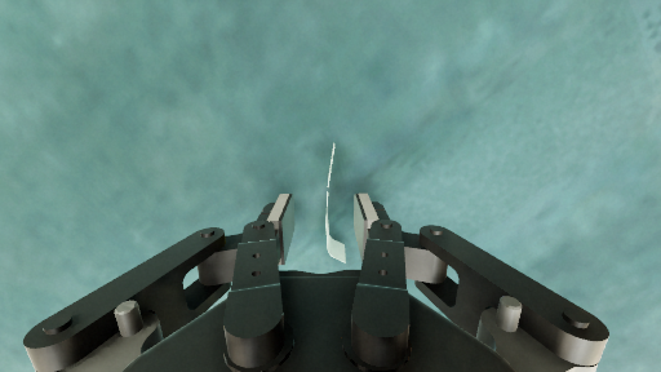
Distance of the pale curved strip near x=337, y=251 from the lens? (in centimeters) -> 16.5 cm
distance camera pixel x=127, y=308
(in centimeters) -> 7.2 cm
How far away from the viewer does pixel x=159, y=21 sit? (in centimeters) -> 13.6 cm
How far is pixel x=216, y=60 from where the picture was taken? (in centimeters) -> 14.2 cm
